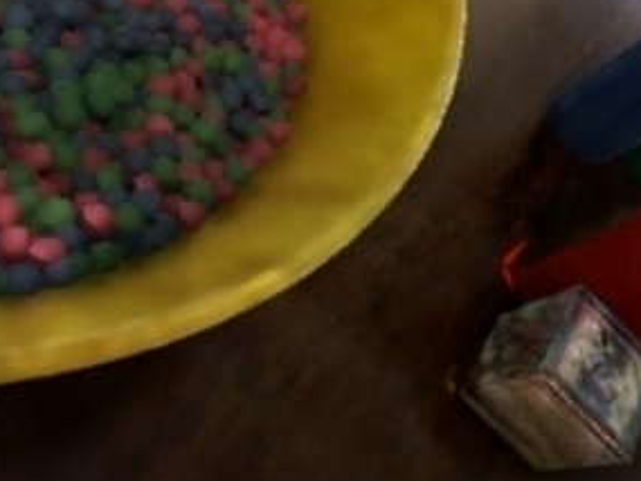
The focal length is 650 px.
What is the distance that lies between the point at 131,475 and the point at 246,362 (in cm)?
3.2

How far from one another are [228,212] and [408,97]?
3.6cm

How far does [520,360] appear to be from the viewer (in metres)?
0.153

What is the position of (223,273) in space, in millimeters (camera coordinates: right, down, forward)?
(-13, 4, 85)

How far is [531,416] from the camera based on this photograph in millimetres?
154

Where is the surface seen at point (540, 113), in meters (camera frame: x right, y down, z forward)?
(0.076, -0.044, 0.224)

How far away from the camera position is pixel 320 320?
156mm

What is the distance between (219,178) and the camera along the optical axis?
0.381ft

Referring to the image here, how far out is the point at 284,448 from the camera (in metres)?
0.141

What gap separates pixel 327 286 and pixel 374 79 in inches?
2.31

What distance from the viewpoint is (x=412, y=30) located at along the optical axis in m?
0.119

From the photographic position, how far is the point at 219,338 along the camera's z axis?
0.143m

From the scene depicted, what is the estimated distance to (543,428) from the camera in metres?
0.155

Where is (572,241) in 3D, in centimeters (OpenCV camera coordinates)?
(7.9, 0.0, 20.7)

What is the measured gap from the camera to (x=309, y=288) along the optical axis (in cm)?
15.8
